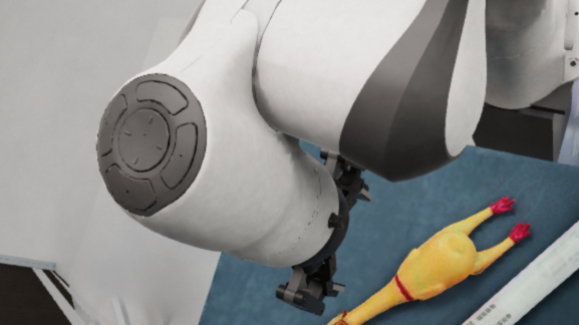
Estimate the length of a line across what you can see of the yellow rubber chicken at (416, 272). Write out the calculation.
Real span ≈ 6.4 cm
Endpoints: (407, 255), (429, 297)
Span in pixels = √((429 - 407)² + (297 - 255)²) = 47 px
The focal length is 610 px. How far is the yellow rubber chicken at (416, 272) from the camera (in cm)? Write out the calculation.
Depth = focal length · real span / span in pixels = 610 · 6.4 / 47 = 83.1 cm
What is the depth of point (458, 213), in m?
0.876
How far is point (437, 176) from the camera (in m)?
0.902
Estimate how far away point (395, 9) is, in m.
0.310
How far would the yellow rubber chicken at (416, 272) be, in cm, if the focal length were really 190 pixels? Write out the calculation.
Depth = focal length · real span / span in pixels = 190 · 6.4 / 47 = 25.9 cm
